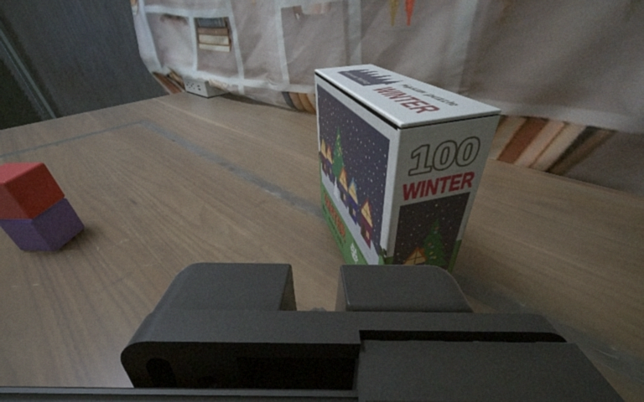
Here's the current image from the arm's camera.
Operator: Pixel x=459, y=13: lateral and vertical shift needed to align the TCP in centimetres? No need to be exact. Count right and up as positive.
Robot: [+18, +17]
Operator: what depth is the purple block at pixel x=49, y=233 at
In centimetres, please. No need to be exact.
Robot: 29
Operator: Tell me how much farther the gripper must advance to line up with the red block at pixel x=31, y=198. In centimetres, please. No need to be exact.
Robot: 13
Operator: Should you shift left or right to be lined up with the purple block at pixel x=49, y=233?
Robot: left
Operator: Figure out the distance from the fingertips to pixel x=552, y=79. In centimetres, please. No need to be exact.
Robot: 41
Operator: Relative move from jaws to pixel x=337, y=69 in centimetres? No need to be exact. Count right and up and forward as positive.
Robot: [+1, +11, +16]
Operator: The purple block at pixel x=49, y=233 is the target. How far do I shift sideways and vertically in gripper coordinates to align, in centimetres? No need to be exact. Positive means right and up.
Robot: [-27, -4]
